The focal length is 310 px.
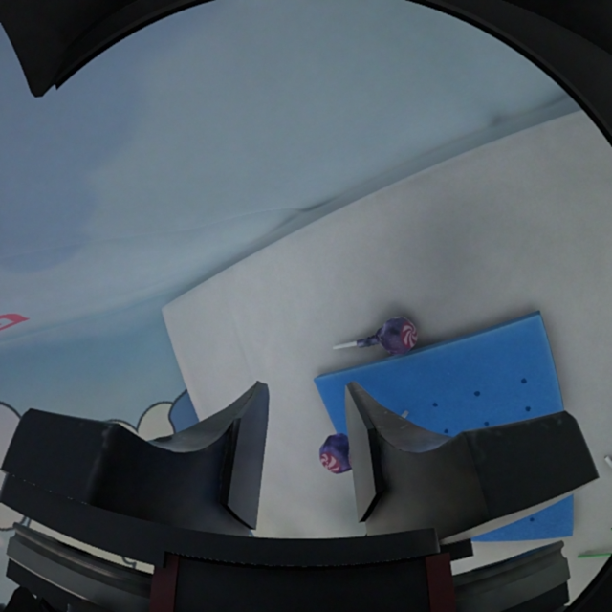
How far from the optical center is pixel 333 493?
1.047 ft

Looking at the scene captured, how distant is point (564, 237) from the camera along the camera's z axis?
13.5 cm

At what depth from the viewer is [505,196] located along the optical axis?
0.154m

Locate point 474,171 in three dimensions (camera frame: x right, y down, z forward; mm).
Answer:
(104, -83, 162)

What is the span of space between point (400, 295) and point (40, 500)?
0.221 metres

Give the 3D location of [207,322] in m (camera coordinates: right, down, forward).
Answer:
(-0.132, 0.022, 0.405)

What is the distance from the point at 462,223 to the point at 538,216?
0.164ft

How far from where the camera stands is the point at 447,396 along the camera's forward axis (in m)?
0.197

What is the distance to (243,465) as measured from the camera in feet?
0.298

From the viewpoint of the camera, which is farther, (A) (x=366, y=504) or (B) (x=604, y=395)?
(B) (x=604, y=395)

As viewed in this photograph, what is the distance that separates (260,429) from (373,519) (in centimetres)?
5.8

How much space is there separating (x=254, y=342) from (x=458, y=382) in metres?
0.222

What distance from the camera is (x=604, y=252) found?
0.391ft

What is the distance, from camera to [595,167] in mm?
111

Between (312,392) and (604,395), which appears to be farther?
(312,392)

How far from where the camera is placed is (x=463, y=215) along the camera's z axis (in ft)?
0.573

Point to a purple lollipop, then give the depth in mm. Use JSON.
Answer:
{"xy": [390, 335], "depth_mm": 202}

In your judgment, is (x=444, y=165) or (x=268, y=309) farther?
(x=268, y=309)
